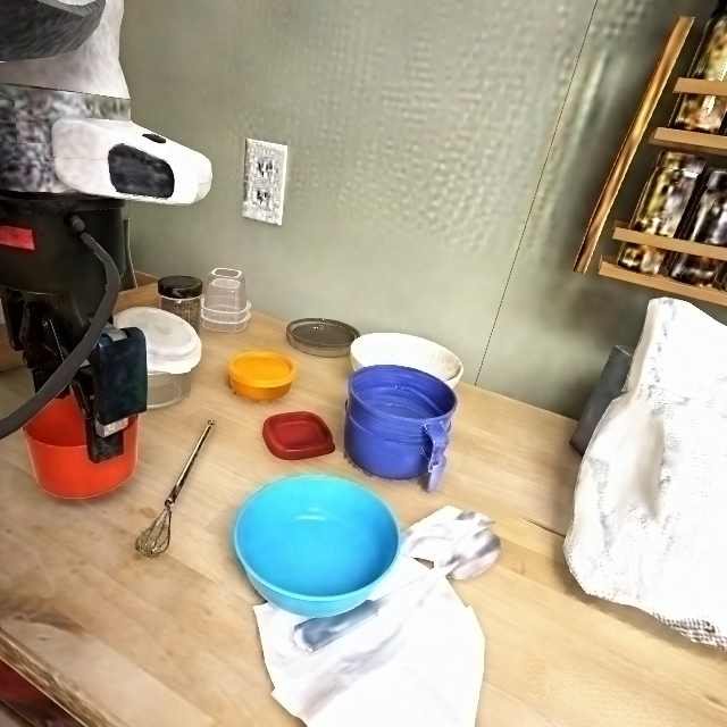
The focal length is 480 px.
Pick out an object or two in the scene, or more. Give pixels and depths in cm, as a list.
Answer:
- small grey dish (332,341): 71.5 cm
- round orange container (261,376): 55.0 cm
- spice rack jar (665,183): 44.5 cm
- clear plastic containers (235,306): 69.0 cm
- dark blue cup (417,401): 51.7 cm
- blue bowl (323,537): 37.9 cm

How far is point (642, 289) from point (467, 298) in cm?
20.6

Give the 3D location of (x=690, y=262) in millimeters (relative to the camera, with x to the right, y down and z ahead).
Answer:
(311, -96, 458)

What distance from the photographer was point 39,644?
28.0 centimetres

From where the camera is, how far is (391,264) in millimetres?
677

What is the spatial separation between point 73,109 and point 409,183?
1.500 ft

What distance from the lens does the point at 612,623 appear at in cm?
35.6

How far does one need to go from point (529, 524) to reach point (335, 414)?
234 millimetres

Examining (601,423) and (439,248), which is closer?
(601,423)

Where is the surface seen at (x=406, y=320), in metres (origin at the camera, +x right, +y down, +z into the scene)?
(0.062, -0.062, 0.698)

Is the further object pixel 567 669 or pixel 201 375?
pixel 201 375

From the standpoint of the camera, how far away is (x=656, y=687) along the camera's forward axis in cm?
31.6

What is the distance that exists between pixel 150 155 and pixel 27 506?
0.946 feet

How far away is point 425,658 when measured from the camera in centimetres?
30.4

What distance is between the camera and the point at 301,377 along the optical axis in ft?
2.025

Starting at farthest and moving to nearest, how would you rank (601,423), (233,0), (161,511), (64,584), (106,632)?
(233,0) > (601,423) > (161,511) > (64,584) > (106,632)

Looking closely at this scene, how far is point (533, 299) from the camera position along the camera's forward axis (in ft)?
2.021

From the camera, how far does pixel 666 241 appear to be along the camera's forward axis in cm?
45.8
